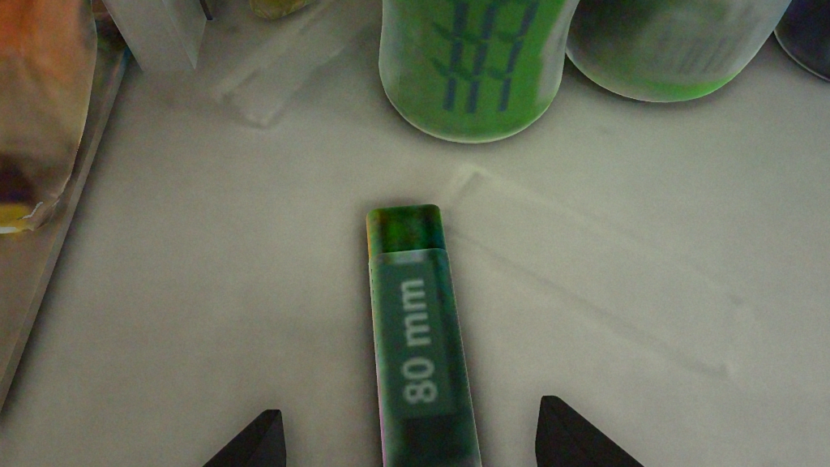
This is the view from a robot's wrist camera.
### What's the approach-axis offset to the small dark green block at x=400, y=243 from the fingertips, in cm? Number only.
5

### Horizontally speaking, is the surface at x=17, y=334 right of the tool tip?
no

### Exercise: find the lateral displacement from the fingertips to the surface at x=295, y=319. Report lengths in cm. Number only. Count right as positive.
-3

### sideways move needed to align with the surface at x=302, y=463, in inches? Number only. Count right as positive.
-1

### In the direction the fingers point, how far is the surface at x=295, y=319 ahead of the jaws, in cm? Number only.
4

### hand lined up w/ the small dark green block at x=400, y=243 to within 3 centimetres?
yes

